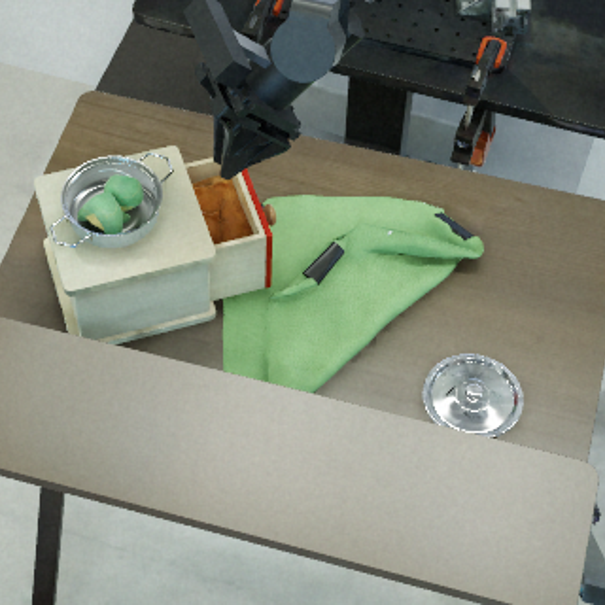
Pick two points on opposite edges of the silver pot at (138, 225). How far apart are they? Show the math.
True size ≈ 9.8 cm
Opposite edges: (60, 200), (162, 200)
Size in the image = 162 - 60 = 102 px
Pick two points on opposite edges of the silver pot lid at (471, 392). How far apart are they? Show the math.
True size ≈ 9.8 cm
Opposite edges: (425, 381), (523, 405)
Size in the image = sqrt((523 - 425)^2 + (405 - 381)^2) = 101 px
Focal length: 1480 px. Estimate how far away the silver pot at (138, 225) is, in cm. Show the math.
Depth = focal length * true size / size in the image = 1480 * 9.8 / 102 = 142.2 cm
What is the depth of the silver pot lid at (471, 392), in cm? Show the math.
Depth = focal length * true size / size in the image = 1480 * 9.8 / 101 = 143.6 cm
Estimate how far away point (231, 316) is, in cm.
151.4
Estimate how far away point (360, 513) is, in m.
1.247
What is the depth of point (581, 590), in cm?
120.7
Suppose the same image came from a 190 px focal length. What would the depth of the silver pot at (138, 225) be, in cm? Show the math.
Depth = focal length * true size / size in the image = 190 * 9.8 / 102 = 18.3 cm
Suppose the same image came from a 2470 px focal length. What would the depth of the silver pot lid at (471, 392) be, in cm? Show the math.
Depth = focal length * true size / size in the image = 2470 * 9.8 / 101 = 239.7 cm
